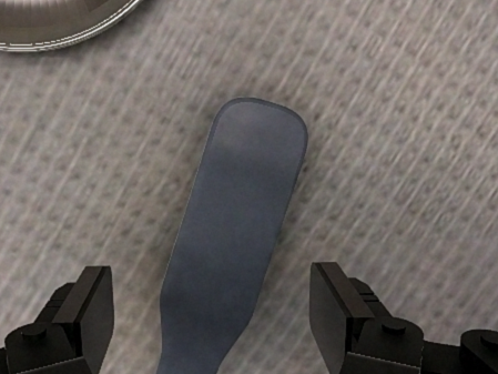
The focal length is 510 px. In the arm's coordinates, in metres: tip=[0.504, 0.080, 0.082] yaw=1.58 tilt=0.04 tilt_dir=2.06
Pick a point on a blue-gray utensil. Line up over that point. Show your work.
Blue-gray utensil: at (234, 262)
Spot straight below the gripper: (205, 240)
Offset right in the image ≈ 0.011 m
Offset up in the image ≈ -0.010 m
Image right, in the arm's axes = (cos(yaw), sin(yaw)) = (cos(1.58), sin(1.58)) = (-0.009, 1.000)
Image up, in the arm's axes = (-sin(yaw), cos(yaw)) = (-1.000, -0.009)
Move = offset right × image right + offset up × image up = 0.011 × (-0.009, 1.000) + (-0.010) × (-1.000, -0.009) = (0.010, 0.011) m
New position = tip + move = (0.504, 0.080) + (0.010, 0.011) = (0.514, 0.091) m
Length of the move = √(0.010² + 0.011²) = 0.015 m
Already lined up (within 0.02 m)? 0.015 < 0.02, so yes
